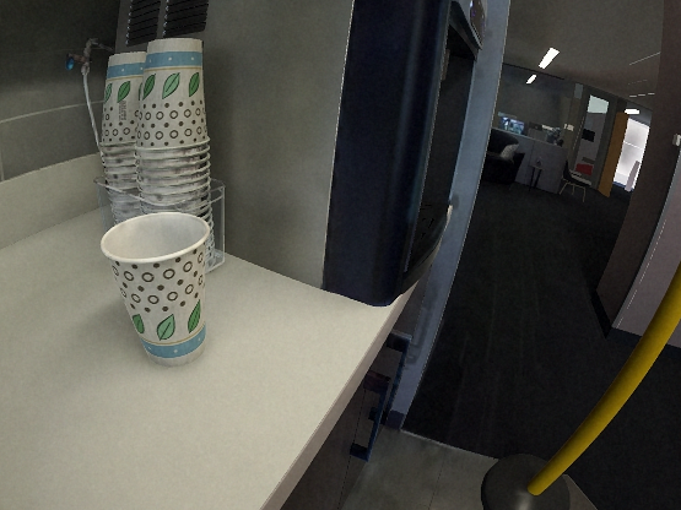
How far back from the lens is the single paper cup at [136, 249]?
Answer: Seen from the camera, the single paper cup at [136, 249] lies at a depth of 26.4cm.
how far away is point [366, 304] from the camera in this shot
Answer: From the viewpoint of this photo, point [366, 304] is 38.4cm away.
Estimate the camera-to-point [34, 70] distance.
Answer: From the viewpoint of this photo, point [34, 70] is 34.7cm away.
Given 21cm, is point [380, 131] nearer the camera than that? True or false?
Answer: False.
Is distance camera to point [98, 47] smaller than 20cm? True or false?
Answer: False.
